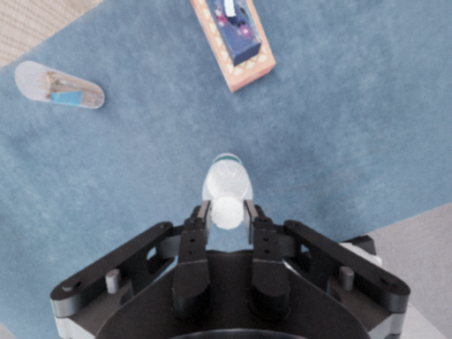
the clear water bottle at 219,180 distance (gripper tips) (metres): 0.035
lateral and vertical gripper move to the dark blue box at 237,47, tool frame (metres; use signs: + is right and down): 0.018, -0.205
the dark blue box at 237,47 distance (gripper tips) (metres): 0.258
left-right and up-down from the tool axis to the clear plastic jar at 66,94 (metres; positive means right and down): -0.275, -0.138
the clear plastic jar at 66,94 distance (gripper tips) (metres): 0.352
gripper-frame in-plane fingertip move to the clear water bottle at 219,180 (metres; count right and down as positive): -0.008, -0.023
